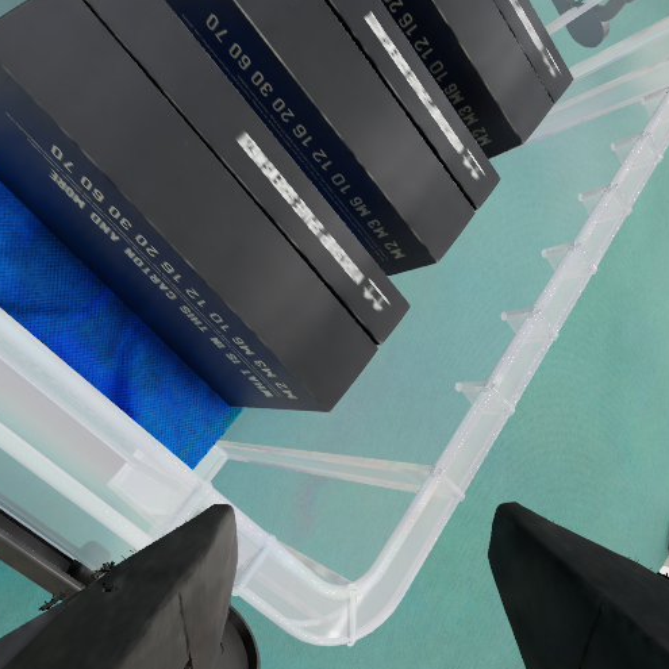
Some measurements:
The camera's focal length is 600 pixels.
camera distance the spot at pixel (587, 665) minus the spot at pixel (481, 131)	-0.203 m
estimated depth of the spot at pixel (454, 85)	0.259 m
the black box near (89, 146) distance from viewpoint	0.165 m
